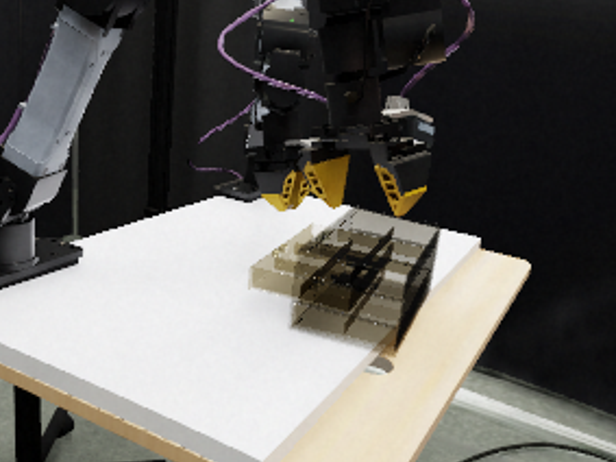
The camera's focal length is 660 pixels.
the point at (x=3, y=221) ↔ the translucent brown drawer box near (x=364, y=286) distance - 43 cm
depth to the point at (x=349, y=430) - 64 cm
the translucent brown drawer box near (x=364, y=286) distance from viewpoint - 74 cm
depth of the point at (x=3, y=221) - 78 cm
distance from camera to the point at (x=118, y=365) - 67 cm
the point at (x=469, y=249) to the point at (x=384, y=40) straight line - 59 cm
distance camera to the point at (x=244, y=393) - 65 cm
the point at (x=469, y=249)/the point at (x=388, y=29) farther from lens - the point at (x=469, y=249)
